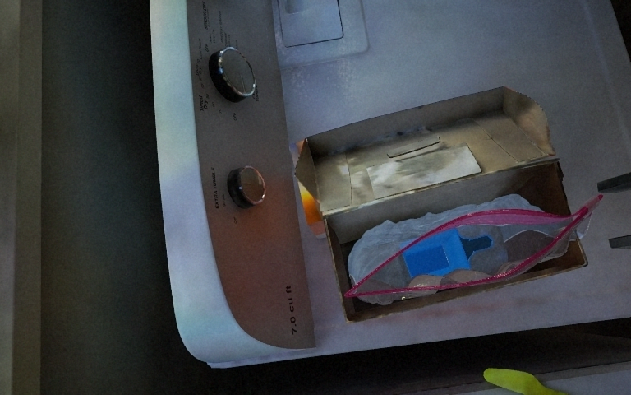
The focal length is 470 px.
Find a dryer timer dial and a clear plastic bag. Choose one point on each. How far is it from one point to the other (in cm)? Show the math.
Dryer timer dial: pixel (237, 68), depth ≈ 61.0 cm
Clear plastic bag: pixel (509, 231), depth ≈ 58.0 cm
Difference across the image ≈ 39.8 cm
Depth difference = 61.0 - 58.0 = 3.0 cm
Distance = √(difference across the image² + depth difference²) = √(39.8² + 3.0²) = 39.9 cm
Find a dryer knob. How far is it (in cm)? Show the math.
Location: (244, 188)
Edge pixels: (239, 168), (252, 206)
Span in the image = √((252 - 239)² + (206 - 168)²) = 40 px
Physical span ≈ 4.9 cm
Depth = focal length × physical span / span in the image = 470 × 4.9 / 40 = 57.6 cm
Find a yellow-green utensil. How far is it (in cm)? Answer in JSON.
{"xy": [512, 381], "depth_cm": 60.0}
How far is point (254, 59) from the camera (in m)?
0.684
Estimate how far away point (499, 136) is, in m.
0.490
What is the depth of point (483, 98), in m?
0.515
